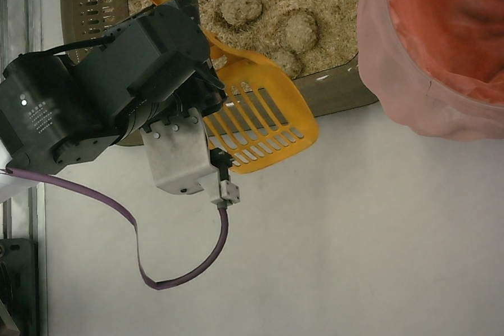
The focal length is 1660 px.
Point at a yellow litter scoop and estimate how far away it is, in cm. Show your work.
Position in the image: (291, 108)
Edge pixels: (214, 33), (280, 161)
Size in pixels = √((280 − 214)² + (161 − 33)²) = 144 px
Physical size ≈ 13.5 cm
Distance from the camera = focal length × physical size / size in pixels = 1660 × 13.5 / 144 = 155.6 cm
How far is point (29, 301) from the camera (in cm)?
174.9
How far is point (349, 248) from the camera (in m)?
1.687
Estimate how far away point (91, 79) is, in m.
1.287
